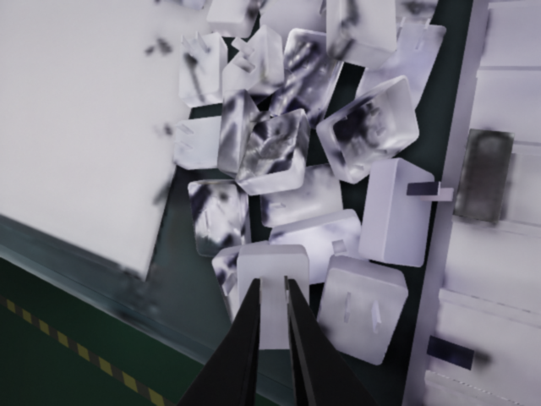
> how far r the fingers from the loose plug housing at (261, 69)
(A) 9.0 cm (B) 18.1 cm (C) 12.8 cm
(C) 12.8 cm
